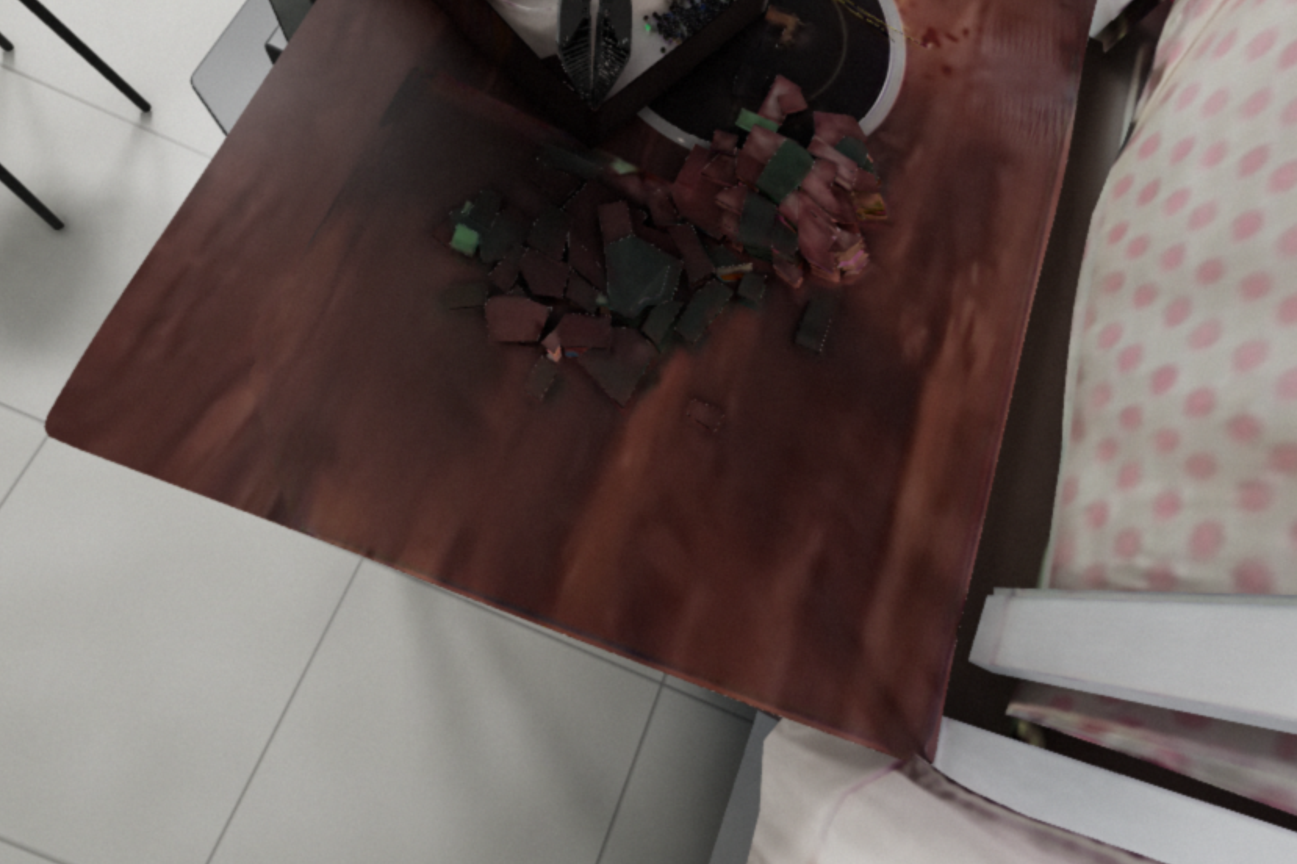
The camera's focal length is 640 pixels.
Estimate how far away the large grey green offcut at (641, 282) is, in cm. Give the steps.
Physical size ~ 6.0 cm
Edge pixels: (607, 265), (672, 298)
Size in pixels = sqrt((672 - 607)**2 + (298 - 265)**2) = 73 px
Depth = focal length * physical size / size in pixels = 640 * 6.0 / 73 = 52.6 cm
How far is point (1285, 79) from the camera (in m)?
0.53
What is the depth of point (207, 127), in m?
1.31
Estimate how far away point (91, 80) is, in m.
1.30
